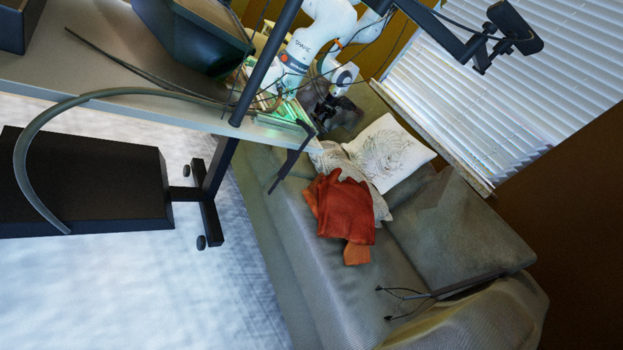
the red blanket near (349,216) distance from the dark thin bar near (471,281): 22 in
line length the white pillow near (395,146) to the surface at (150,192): 49 in
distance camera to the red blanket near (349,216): 42 in
